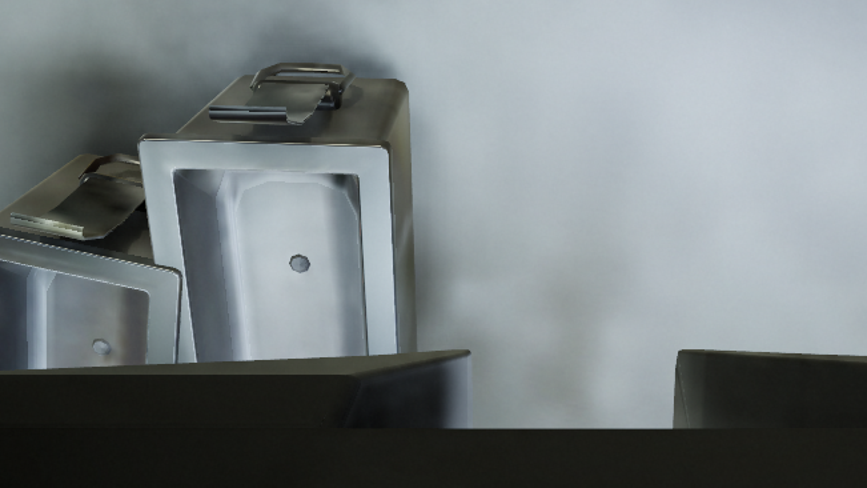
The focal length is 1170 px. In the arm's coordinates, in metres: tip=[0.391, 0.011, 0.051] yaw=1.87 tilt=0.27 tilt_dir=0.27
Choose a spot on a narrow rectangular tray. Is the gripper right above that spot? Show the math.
Narrow rectangular tray: at (314, 156)
Going straight down, the gripper lands at: (550, 118)
Error right in the image ≈ -0.031 m
Error up in the image ≈ 0.013 m (measured parallel to the ground, though from here the point appears below the landing spot)
Image right, in the arm's axes = (cos(yaw), sin(yaw)) = (cos(1.87), sin(1.87)) = (-0.295, 0.956)
Image up, in the arm's axes = (-sin(yaw), cos(yaw)) = (-0.956, -0.295)
Move = error right * image right + error up * image up = -0.031 * (-0.295, 0.956) + 0.013 * (-0.956, -0.295) = (-0.003, -0.033) m
Target = tip + move = (0.391, 0.011) + (-0.003, -0.033) = (0.388, -0.022) m
Distance to move = sqrt((-0.003)^2 + (-0.033)^2) = 0.033 m
Lined up (within 0.02 m)? 0.033 >= 0.02, so no
